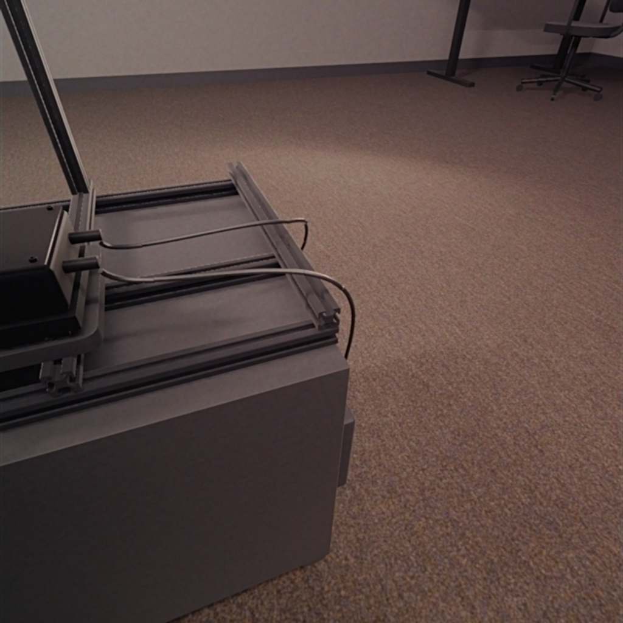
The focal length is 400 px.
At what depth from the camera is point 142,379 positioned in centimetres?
30.0

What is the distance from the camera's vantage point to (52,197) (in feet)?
5.598

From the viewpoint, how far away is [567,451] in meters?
0.820

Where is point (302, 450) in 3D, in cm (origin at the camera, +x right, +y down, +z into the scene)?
(-0.9, 13.5, 39.2)

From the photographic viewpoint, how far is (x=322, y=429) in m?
0.381

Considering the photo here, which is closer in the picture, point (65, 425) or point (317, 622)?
point (65, 425)

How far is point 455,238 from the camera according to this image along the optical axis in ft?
4.876

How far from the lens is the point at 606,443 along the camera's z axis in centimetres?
83.6

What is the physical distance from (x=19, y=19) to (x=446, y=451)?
2.945ft

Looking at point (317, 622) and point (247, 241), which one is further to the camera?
point (317, 622)

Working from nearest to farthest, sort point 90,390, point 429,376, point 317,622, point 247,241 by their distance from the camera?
1. point 90,390
2. point 247,241
3. point 317,622
4. point 429,376

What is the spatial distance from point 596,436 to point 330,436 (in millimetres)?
751

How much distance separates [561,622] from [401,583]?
0.771 feet

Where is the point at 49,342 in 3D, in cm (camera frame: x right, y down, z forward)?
(-17.8, 2.1, 27.4)

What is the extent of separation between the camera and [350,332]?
383 millimetres

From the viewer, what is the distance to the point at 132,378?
297 mm

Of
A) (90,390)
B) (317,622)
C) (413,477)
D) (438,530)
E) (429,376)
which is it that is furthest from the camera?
(429,376)

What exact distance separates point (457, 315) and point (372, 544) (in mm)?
679

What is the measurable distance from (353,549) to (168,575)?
0.337m

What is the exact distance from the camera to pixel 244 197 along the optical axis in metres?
0.519

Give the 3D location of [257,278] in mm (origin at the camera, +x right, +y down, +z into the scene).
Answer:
(-57, -35, 424)

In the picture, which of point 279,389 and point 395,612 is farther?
point 395,612

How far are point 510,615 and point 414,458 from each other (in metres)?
0.273
